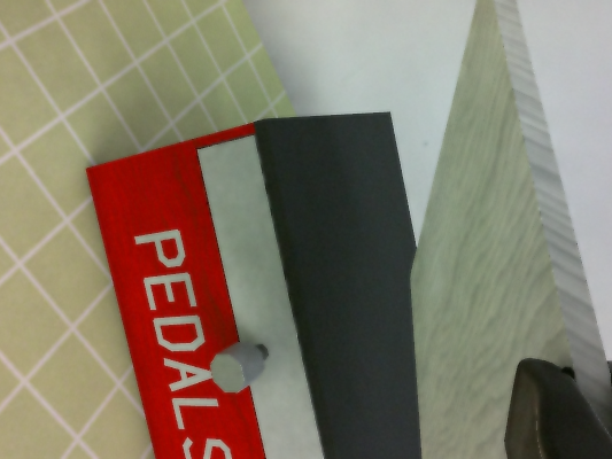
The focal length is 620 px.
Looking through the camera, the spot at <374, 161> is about 40cm away.
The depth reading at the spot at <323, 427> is 32cm.
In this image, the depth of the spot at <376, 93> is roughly 54cm.
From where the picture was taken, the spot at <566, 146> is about 50cm away.
